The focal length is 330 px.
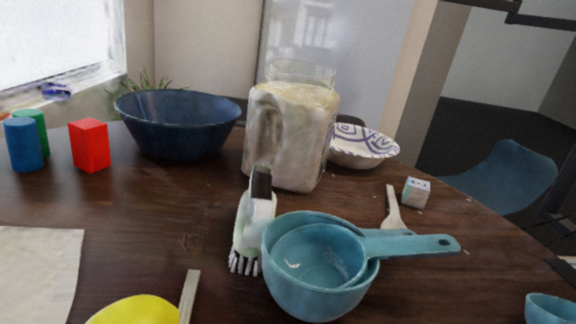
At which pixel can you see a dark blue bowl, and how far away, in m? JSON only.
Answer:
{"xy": [211, 125], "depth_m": 0.426}

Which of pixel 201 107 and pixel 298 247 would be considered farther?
pixel 201 107

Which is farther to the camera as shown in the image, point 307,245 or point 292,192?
point 292,192

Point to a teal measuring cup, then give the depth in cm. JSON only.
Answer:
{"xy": [323, 306], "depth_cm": 22.6}

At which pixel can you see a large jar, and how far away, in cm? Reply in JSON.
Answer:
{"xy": [295, 131], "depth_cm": 39.3}

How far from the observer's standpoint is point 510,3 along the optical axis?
0.882 m

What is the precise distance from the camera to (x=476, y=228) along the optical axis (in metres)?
0.420

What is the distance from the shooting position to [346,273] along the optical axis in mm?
278

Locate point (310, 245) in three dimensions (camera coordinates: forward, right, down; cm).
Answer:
(30.1, 2.1, 7.6)

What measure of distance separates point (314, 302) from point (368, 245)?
0.217ft

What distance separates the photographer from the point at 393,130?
2082 millimetres

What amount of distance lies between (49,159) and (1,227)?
0.472 ft

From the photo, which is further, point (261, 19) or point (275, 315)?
point (261, 19)

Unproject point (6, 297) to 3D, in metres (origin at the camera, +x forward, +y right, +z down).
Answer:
(0.238, -0.202, 0.097)

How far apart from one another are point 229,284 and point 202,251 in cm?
4.8

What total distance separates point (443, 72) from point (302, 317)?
6.580 ft

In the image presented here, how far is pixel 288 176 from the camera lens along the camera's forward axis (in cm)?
42.1

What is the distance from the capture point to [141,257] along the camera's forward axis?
29.2cm

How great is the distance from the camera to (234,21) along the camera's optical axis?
1.843 m

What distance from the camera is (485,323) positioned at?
284 mm

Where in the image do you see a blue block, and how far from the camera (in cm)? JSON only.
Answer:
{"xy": [29, 143], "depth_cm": 37.1}

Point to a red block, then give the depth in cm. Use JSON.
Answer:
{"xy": [88, 150], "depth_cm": 38.8}
